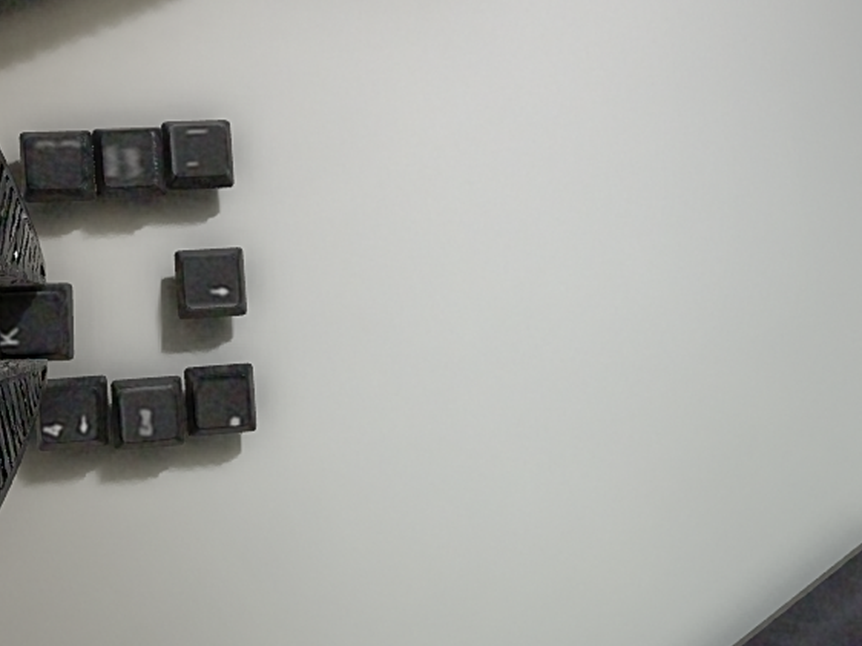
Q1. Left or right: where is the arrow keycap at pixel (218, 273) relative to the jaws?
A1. Right.

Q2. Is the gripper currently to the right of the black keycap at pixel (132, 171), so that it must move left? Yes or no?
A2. No.

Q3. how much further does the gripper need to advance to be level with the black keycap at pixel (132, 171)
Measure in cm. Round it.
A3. 2 centimeters.

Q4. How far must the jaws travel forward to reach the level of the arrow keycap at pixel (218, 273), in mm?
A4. 25 millimeters.

